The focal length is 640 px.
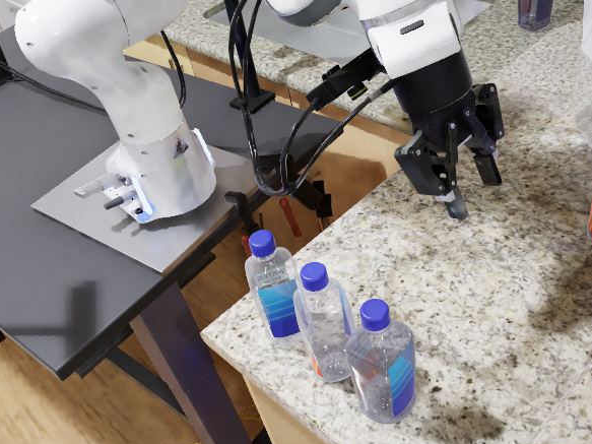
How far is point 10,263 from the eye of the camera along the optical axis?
115.6 centimetres

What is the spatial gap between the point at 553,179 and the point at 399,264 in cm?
29.7

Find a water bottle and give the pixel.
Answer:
(384,365)

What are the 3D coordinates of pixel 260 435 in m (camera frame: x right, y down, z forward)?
(-0.090, 0.541, 1.614)

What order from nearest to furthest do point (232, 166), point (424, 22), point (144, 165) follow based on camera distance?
point (424, 22)
point (144, 165)
point (232, 166)

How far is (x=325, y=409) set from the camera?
0.780 metres

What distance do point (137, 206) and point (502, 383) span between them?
0.679 meters

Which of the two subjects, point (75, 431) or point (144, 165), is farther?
point (75, 431)

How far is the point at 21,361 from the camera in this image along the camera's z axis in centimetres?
209.9

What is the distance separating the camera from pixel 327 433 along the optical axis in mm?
756

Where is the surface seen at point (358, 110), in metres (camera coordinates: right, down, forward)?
(0.057, -0.101, 0.581)

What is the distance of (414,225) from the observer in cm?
98.8

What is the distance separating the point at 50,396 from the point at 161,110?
1.311 metres

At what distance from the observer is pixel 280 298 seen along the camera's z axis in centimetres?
79.2

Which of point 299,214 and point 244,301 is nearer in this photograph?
point 244,301

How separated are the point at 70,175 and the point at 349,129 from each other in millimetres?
593

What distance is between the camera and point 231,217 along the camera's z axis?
113.4 centimetres

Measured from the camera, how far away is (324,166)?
158.2cm
